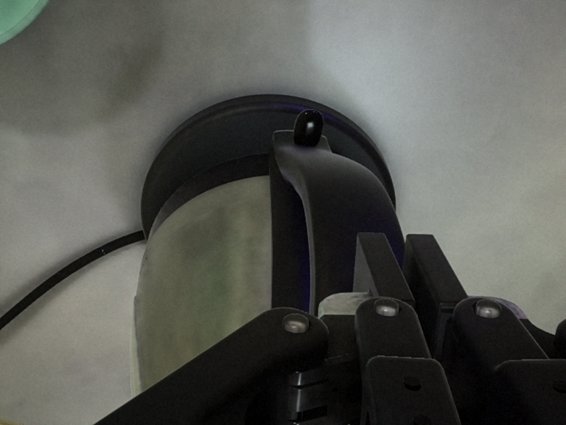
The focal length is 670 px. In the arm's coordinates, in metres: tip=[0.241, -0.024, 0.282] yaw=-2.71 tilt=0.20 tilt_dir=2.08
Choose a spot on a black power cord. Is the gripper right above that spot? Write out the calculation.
Black power cord: at (79, 263)
Going straight down, the gripper lands at: (326, 9)
Error right in the picture ~ -0.152 m
Error up in the picture ~ -0.171 m
Picture right, in the arm's axes = (cos(yaw), sin(yaw)) = (cos(-2.71), sin(-2.71)) = (-0.908, -0.418)
Picture up, in the arm's axes = (-sin(yaw), cos(yaw)) = (0.418, -0.908)
Move = error right * picture right + error up * picture up = -0.152 * (-0.908, -0.418) + (-0.171) * (0.418, -0.908) = (0.067, 0.219) m
New position = tip + move = (0.241, -0.024) + (0.067, 0.219) = (0.308, 0.195) m
Distance to move = sqrt(0.067**2 + 0.219**2) = 0.229 m
Lined up (within 0.02 m)? 0.229 >= 0.02, so no
